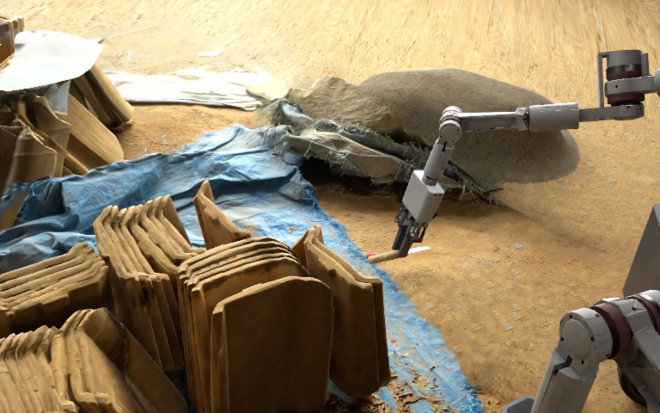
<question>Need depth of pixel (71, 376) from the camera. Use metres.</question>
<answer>around 1.01 metres</answer>
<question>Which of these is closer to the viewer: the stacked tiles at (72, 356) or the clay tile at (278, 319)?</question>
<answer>the stacked tiles</answer>
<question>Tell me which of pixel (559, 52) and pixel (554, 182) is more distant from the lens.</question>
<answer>pixel (559, 52)</answer>
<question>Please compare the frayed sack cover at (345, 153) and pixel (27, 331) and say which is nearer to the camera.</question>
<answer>pixel (27, 331)</answer>
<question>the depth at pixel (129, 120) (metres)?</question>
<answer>around 2.10 metres</answer>
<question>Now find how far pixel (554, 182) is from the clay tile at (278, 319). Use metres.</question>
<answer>around 1.12 metres</answer>
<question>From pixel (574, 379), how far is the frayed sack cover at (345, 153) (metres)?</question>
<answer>around 1.34 metres</answer>
